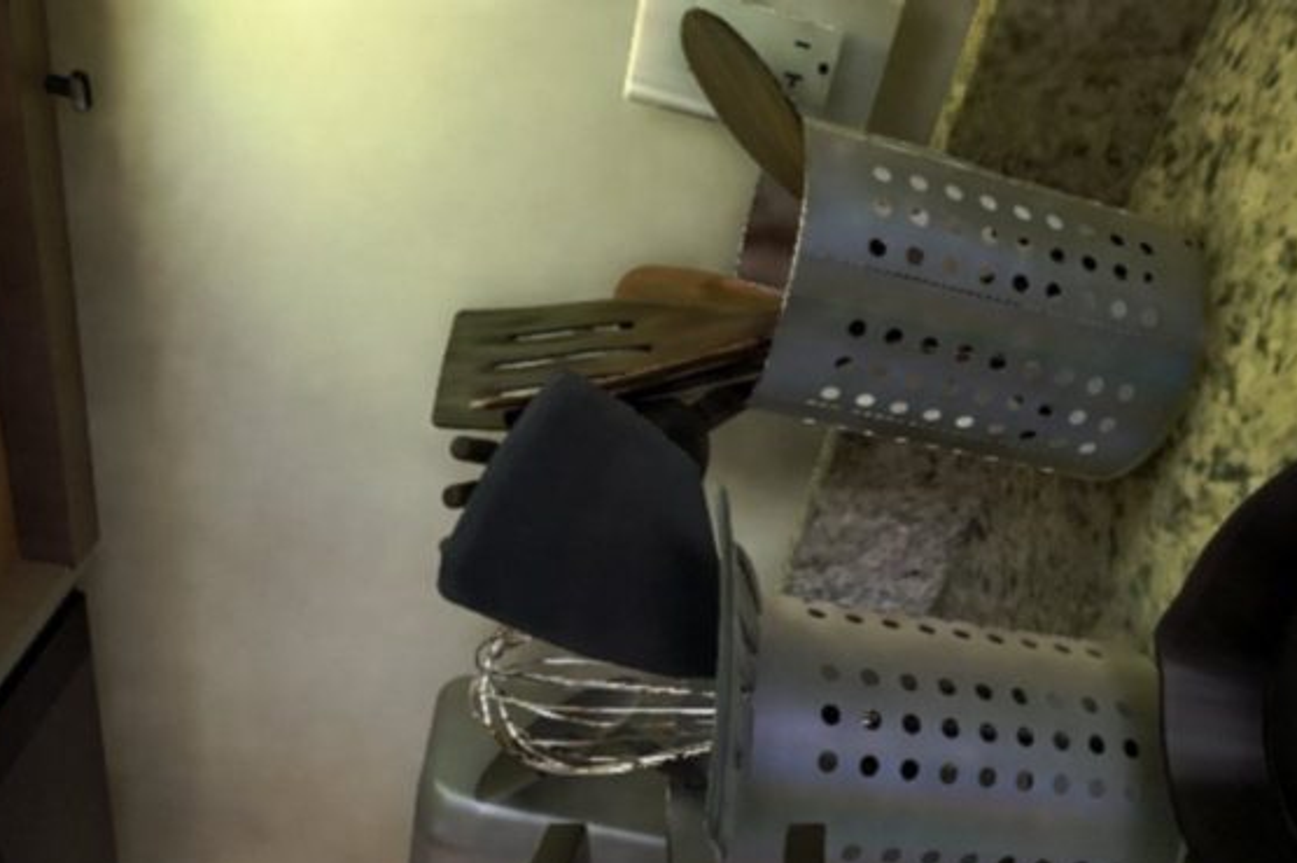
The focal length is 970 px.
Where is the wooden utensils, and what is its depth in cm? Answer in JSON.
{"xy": [679, 372], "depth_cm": 35.3}
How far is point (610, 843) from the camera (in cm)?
49.1
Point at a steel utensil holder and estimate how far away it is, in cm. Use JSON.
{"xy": [1127, 344], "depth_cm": 39.0}
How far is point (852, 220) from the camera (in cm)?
35.4
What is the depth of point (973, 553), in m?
0.573
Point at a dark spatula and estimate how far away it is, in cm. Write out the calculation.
Position in the image: (549, 551)
Opposite edges: (564, 649), (657, 429)
Size in the image = sqrt((657 - 564)^2 + (649 - 429)^2) = 239 px
Actual size ≈ 7.6 cm
Depth = focal length * actual size / size in the image = 970 * 7.6 / 239 = 30.8 cm
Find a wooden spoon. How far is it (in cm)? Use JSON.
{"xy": [728, 78], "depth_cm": 39.1}
